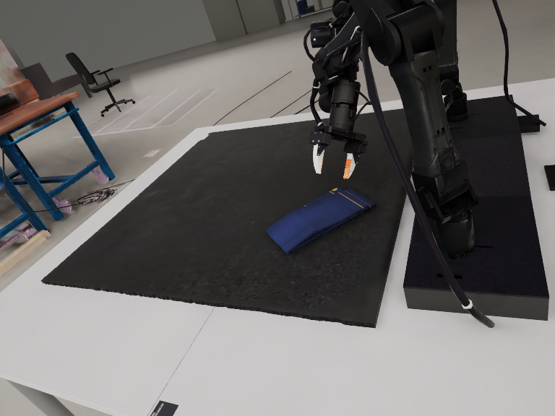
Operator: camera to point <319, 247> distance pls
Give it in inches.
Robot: ~35.0 in
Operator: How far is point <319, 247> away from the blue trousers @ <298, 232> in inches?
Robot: ~2.5 in
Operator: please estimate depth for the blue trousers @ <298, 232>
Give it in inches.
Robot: ~36.2 in
